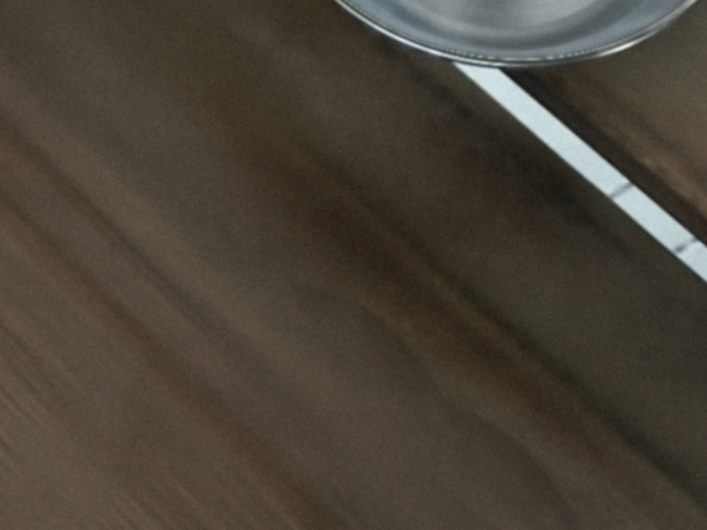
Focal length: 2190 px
(1) What's the range from the camera to pixel (x=325, y=304)?
Solution: approx. 78.2 centimeters
(2) Distance from pixel (x=326, y=195) to pixel (x=231, y=386)?
Solution: approx. 8.5 centimeters
(3) Could you tell me how far apart pixel (x=25, y=35) and pixel (x=160, y=404) really are?
Solution: approx. 16.5 centimeters
(4) What's the z-distance of pixel (x=231, y=386) from the camera?
Solution: approx. 76.6 centimeters
(5) Find the distance between pixel (x=25, y=35) and the camera.
Solution: approx. 83.4 centimeters
(6) How far is pixel (x=326, y=195) from where the picture was taken?
Solution: approx. 80.4 centimeters
